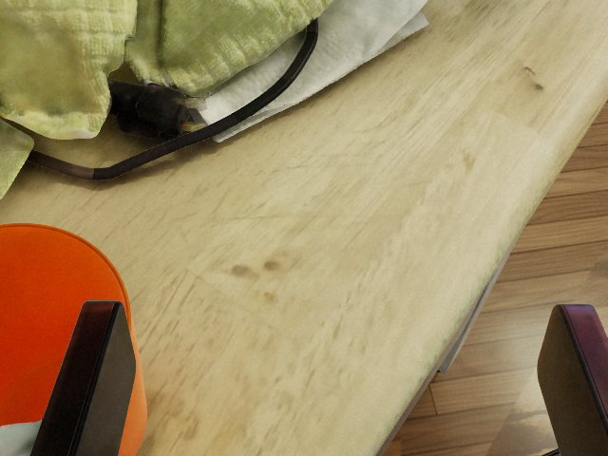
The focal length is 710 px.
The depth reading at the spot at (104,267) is 0.222m.
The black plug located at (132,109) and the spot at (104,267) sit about 0.137m from each other.
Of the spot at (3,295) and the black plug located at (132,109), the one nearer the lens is the spot at (3,295).
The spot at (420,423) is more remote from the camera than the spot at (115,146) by 0.856m.
